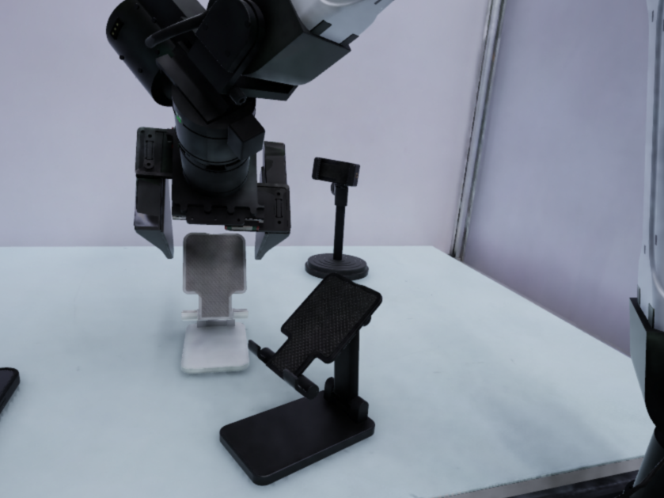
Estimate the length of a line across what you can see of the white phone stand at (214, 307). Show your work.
Real span ≈ 14.8 cm
Endpoints: (214, 234), (214, 372)
Span in the image = 372 − 234 = 138 px
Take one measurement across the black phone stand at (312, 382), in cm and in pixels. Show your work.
Real span ≈ 10.2 cm
Endpoints: (281, 345), (360, 440)
Span in the image = √((360 − 281)² + (440 − 345)²) = 124 px
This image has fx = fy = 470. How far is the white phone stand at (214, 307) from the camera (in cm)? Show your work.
Distance from the camera = focal length × real span / span in the image = 470 × 14.8 / 138 = 50.4 cm
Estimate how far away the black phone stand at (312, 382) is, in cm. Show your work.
Distance from the camera = focal length × real span / span in the image = 470 × 10.2 / 124 = 38.7 cm
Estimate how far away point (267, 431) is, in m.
0.377
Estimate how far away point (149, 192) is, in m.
0.428
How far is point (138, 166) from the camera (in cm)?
42.6
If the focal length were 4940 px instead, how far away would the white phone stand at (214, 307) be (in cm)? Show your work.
Distance from the camera = focal length × real span / span in the image = 4940 × 14.8 / 138 = 529.8 cm
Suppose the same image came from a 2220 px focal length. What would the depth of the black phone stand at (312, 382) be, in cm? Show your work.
Distance from the camera = focal length × real span / span in the image = 2220 × 10.2 / 124 = 182.6 cm
